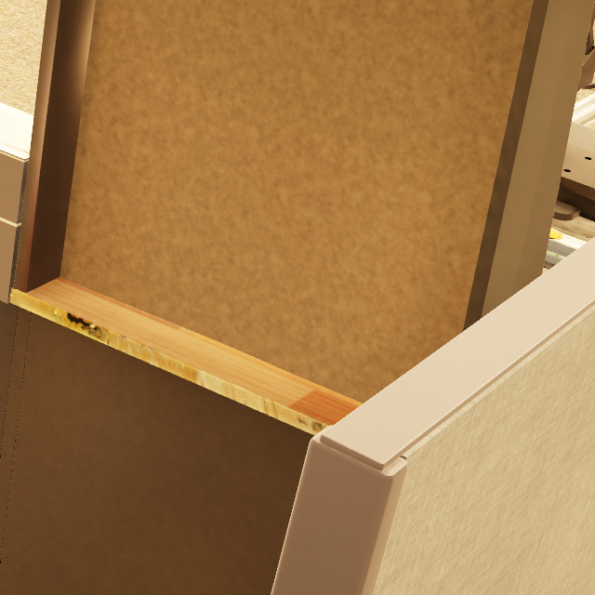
<question>Say which is nearer to the lens: the surface at (446,533) or the surface at (515,189).</question>
<answer>That's the surface at (446,533).</answer>
<question>Say whether the surface at (51,372) is located less than 3.2 m from the camera that shot this.</question>
<answer>yes</answer>
<question>What is the direct line distance between the surface at (15,332) and the surface at (446,533)? A rough figure will do.</question>
<answer>It comes to 0.6 m.</answer>
